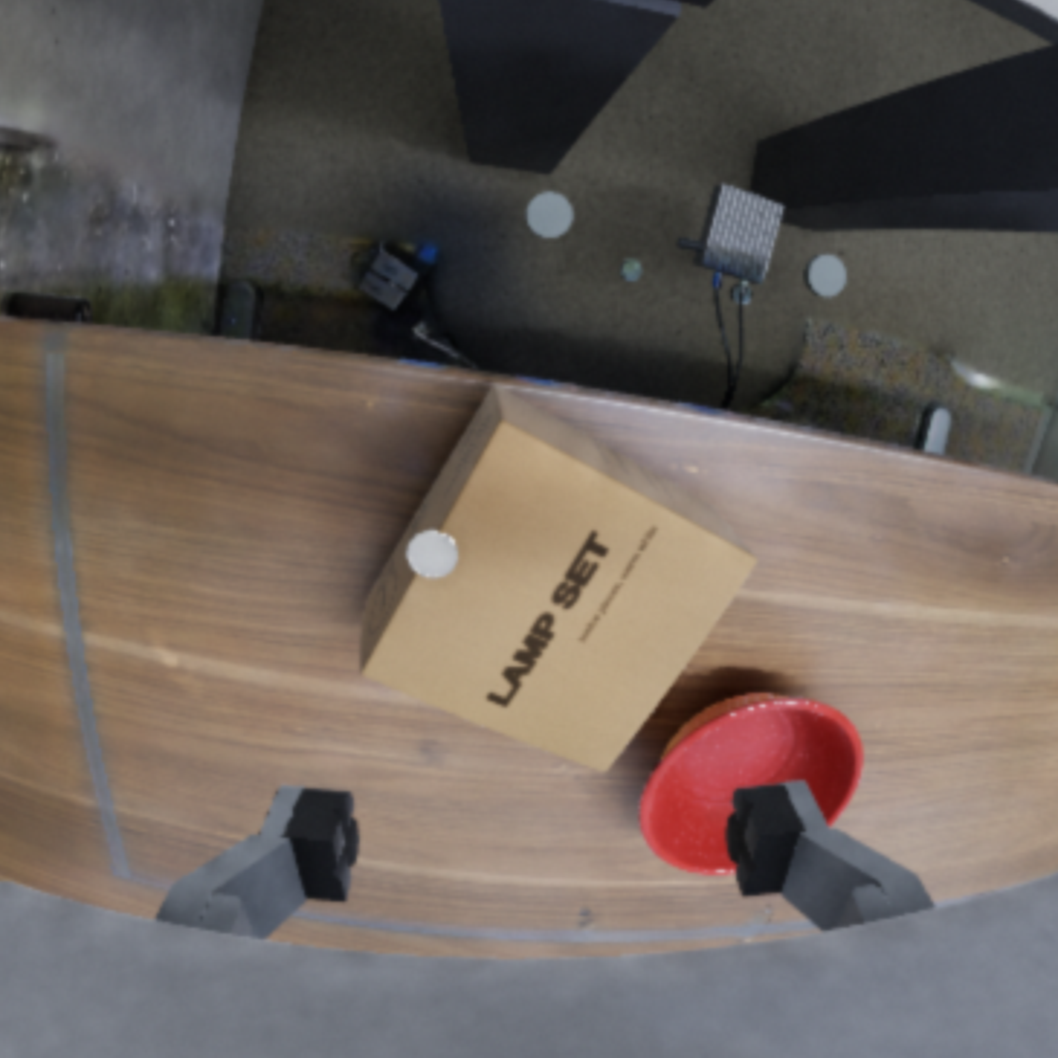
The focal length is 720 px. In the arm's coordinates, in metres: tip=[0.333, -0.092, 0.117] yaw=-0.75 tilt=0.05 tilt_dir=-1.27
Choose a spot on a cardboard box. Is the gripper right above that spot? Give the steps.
Cardboard box: pixel (627, 601)
Where the gripper would land: (510, 494)
Error right in the image ≈ 0.058 m
Error up in the image ≈ -0.057 m
Image right, in the arm's axes = (cos(yaw), sin(yaw)) = (cos(-0.75), sin(-0.75)) = (0.732, -0.682)
Image up, in the arm's axes = (-sin(yaw), cos(yaw)) = (0.682, 0.732)
Move = error right × image right + error up × image up = 0.058 × (0.732, -0.682) + (-0.057) × (0.682, 0.732) = (0.004, -0.081) m
New position = tip + move = (0.333, -0.092) + (0.004, -0.081) = (0.337, -0.173) m
Length of the move = √(0.004² + (-0.081)²) = 0.081 m
Lined up (within 0.02 m)? 0.081 ≥ 0.02, so no
